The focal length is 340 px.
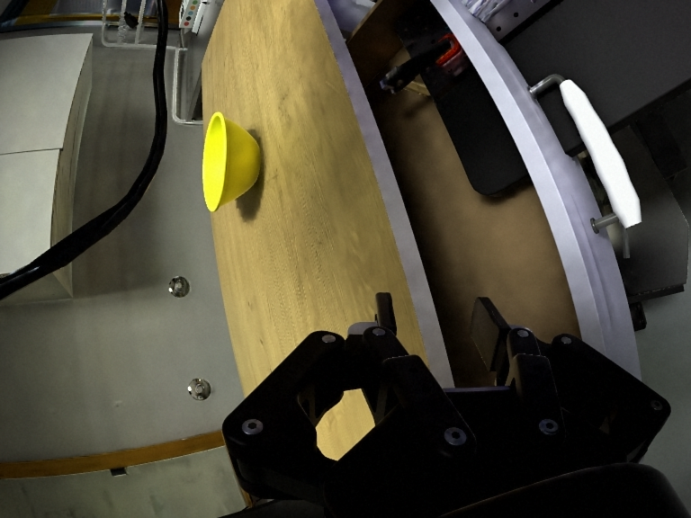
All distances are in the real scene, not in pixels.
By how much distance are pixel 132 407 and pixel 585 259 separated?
118.4 cm

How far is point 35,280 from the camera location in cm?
8.8

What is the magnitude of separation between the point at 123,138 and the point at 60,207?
51.0cm

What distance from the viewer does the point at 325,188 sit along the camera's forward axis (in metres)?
0.38

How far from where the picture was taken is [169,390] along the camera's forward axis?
0.95 m

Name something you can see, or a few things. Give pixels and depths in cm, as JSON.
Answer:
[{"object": "yellow bowl", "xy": [226, 173], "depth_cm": 46.6}]

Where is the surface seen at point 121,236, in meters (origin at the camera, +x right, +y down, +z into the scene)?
(-0.805, -0.079, 1.025)

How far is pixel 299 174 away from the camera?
0.42 metres

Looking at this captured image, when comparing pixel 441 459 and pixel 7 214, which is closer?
pixel 441 459

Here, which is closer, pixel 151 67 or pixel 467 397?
pixel 467 397

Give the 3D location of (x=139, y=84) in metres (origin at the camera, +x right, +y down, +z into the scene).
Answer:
(-0.974, -0.825, 1.238)

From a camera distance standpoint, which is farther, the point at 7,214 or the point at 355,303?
the point at 7,214

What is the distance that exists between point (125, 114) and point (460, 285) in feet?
4.92

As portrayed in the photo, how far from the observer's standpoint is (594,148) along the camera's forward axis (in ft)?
0.69

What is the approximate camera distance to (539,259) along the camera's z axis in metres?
0.31

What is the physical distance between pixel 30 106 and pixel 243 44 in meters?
0.81

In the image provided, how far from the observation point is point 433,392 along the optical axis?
0.08m

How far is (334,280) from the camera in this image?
1.234 feet
